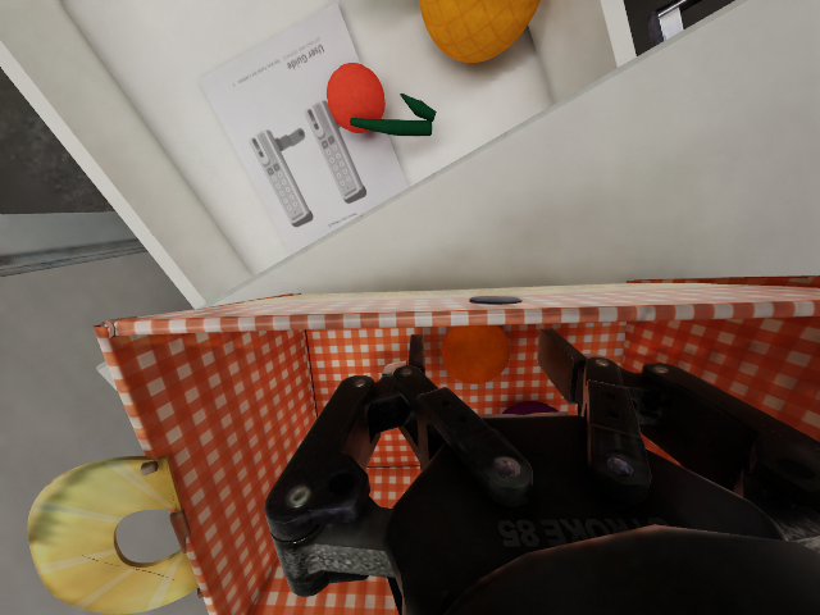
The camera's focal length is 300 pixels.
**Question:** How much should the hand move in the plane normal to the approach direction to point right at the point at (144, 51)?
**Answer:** The sideways and vertical offset from the gripper's axis to the point at (144, 51) is 29.5 cm left and 21.4 cm up.

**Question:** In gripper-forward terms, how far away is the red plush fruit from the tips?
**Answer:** Close to 13.8 cm.

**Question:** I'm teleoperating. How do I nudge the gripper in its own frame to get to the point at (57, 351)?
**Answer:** You'd move 34.0 cm left, 4.3 cm down and 6.7 cm forward.

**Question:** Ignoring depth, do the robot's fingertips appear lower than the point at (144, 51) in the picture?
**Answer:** Yes.

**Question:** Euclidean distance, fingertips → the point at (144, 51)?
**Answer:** Close to 40.9 cm.

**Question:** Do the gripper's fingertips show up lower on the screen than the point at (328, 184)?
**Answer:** Yes.

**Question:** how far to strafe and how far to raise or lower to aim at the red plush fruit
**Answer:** 7.7 cm left and 15.9 cm up.

